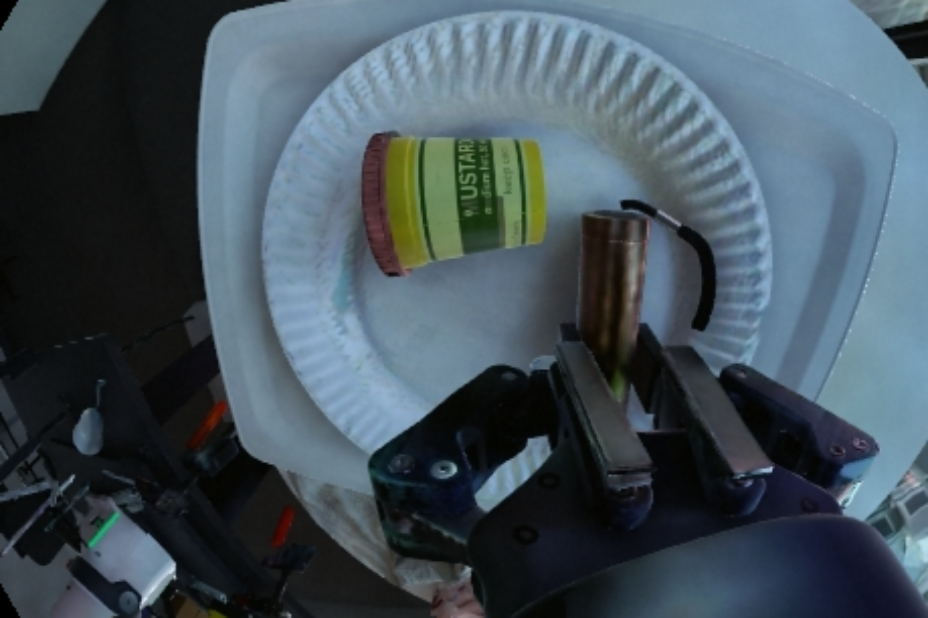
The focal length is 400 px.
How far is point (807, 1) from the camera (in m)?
0.219
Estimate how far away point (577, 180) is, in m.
0.153
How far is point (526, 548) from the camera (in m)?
0.064
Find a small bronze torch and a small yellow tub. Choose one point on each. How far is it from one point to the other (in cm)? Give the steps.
Small bronze torch: pixel (613, 320), depth ≈ 14.4 cm
Small yellow tub: pixel (482, 184), depth ≈ 11.6 cm
Difference across the image ≈ 6.1 cm
Depth difference = 14.4 − 11.6 = 2.8 cm
Distance = √(difference across the image² + depth difference²) = √(6.1² + 2.8²) = 6.7 cm
